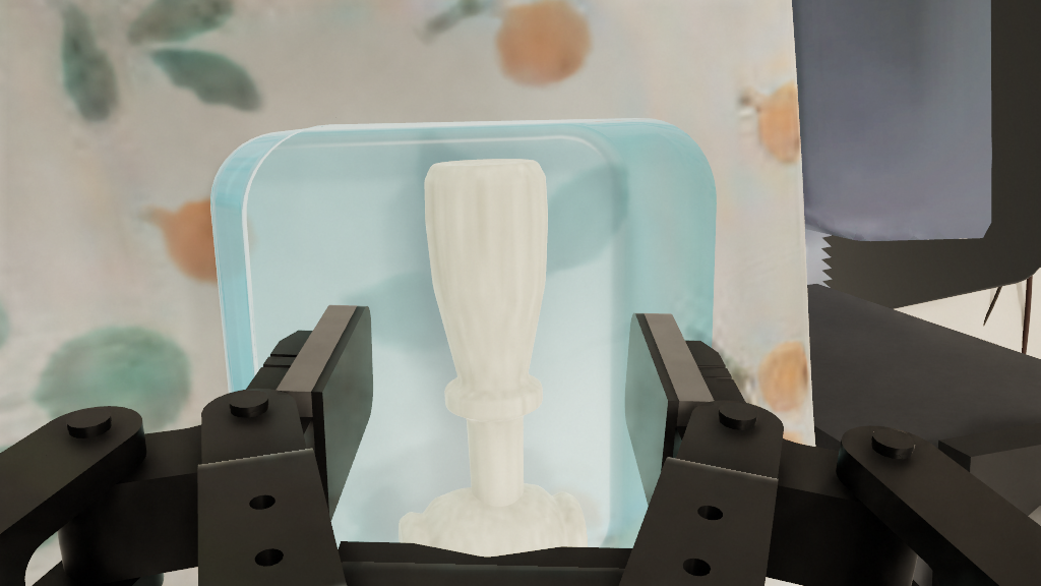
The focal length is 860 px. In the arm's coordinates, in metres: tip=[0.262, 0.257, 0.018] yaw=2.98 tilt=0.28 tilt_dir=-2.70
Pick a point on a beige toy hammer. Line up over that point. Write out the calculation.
Beige toy hammer: pixel (484, 198)
Where the gripper would land: (448, 299)
Gap right in the image: about 0.007 m
Gap up in the image: about 0.024 m
Image right, in the arm's axes = (cos(yaw), sin(yaw)) = (cos(2.98), sin(2.98)) = (-0.987, 0.161)
Image up, in the arm's axes = (-sin(yaw), cos(yaw)) = (-0.161, -0.987)
Move = gap right * image right + gap up * image up = 0.007 * (-0.987, 0.161) + 0.024 * (-0.161, -0.987) = (-0.011, -0.023) m
Target = tip + move = (0.262, 0.257) + (-0.011, -0.023) = (0.251, 0.234) m
Length of the move = sqrt((-0.011)^2 + (-0.023)^2) = 0.025 m
Lined up to begin with (within 0.02 m)? 0.025 >= 0.02, so no
